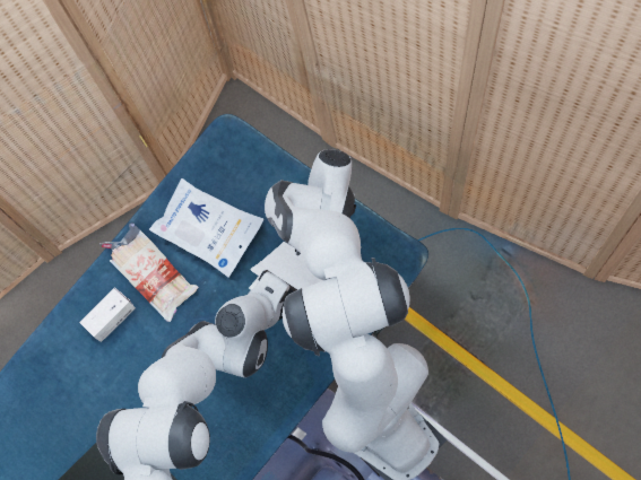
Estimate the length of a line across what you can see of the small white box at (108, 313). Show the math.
Actual size ≈ 13.1 cm
Endpoints: (89, 333), (125, 297)
Apparent size = √((125 − 89)² + (333 − 297)²) = 51 px
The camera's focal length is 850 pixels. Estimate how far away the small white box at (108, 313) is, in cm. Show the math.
Depth = focal length × actual size / apparent size = 850 × 13.1 / 51 = 218.3 cm
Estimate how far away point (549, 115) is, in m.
2.072
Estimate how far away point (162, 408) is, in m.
1.557
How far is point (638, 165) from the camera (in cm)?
206.4
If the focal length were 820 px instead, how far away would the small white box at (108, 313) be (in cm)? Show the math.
Depth = focal length × actual size / apparent size = 820 × 13.1 / 51 = 210.6 cm
